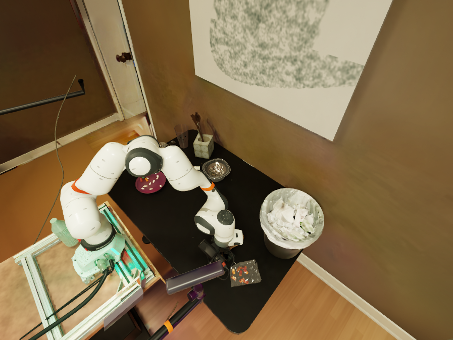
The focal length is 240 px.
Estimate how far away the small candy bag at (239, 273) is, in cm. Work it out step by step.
True size ≈ 13.7 cm
Edges: (230, 276), (258, 270)
Size in the image = √((258 − 230)² + (276 − 270)²) = 29 px
Distance from the camera = focal length × true size / size in the image = 240 × 13.7 / 29 = 113.4 cm
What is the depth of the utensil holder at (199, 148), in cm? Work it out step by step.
True size ≈ 16.8 cm
Edges: (201, 157), (205, 134)
Size in the image = √((205 − 201)² + (157 − 134)²) = 23 px
Distance from the camera = focal length × true size / size in the image = 240 × 16.8 / 23 = 175.3 cm
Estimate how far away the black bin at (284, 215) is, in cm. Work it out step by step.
True size ≈ 28.4 cm
Edges: (269, 193), (307, 246)
Size in the image = √((307 − 269)² + (246 − 193)²) = 65 px
Distance from the camera = focal length × true size / size in the image = 240 × 28.4 / 65 = 104.9 cm
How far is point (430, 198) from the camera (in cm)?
96.8
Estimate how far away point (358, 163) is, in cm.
110.6
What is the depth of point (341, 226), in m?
1.399
